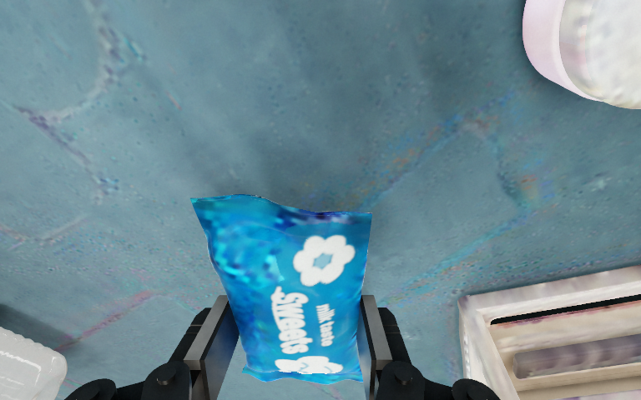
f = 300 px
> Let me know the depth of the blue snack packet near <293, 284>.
About 10.5 centimeters
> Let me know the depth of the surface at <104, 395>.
About 8.2 centimeters
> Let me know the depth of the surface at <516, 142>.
About 13.2 centimeters
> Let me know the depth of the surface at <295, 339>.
About 12.4 centimeters
